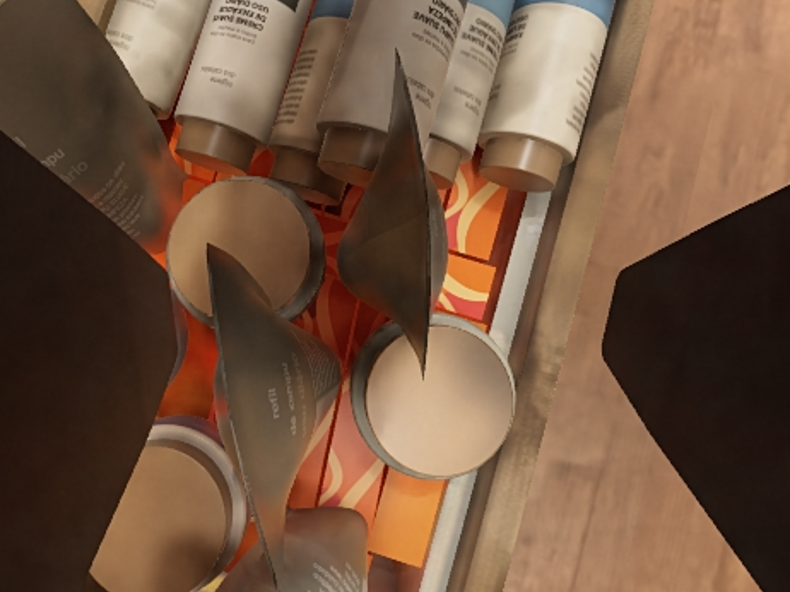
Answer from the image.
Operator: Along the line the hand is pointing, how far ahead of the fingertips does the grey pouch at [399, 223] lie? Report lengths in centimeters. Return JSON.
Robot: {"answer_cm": 15.0}
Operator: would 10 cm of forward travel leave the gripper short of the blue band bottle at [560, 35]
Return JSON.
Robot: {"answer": true}
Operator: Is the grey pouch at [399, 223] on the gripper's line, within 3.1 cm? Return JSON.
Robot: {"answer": false}
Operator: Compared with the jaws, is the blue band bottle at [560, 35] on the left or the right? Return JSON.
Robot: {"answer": "right"}
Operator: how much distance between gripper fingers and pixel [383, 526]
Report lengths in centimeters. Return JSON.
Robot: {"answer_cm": 35.1}
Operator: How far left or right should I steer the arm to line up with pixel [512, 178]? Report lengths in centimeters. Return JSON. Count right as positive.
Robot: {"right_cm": 10.0}
